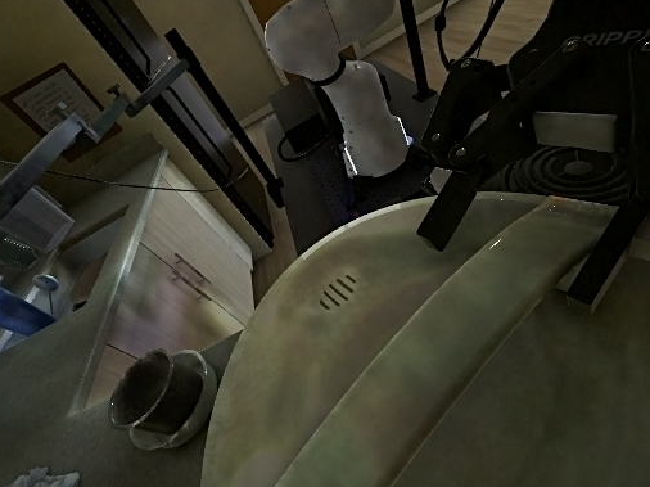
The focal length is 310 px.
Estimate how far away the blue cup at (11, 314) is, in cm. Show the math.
Real size ≈ 9.2 cm
Edge pixels: (7, 329), (18, 296)
Size in pixels = √((18 − 7)² + (329 − 296)²) = 35 px
Depth = focal length × real size ÷ size in pixels = 310 × 9.2 ÷ 35 = 81.5 cm
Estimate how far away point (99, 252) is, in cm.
132.6
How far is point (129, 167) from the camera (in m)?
1.549
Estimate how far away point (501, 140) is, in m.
0.146
